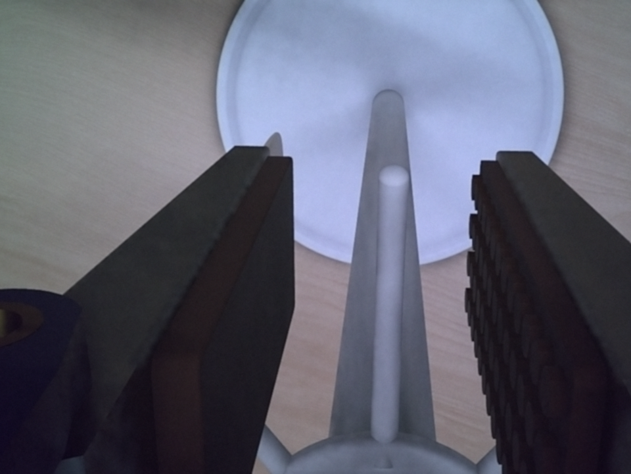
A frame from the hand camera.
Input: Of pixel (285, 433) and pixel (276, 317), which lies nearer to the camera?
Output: pixel (276, 317)
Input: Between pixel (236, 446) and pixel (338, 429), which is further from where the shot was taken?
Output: pixel (338, 429)
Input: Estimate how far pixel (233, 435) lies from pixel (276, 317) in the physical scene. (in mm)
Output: about 26 mm
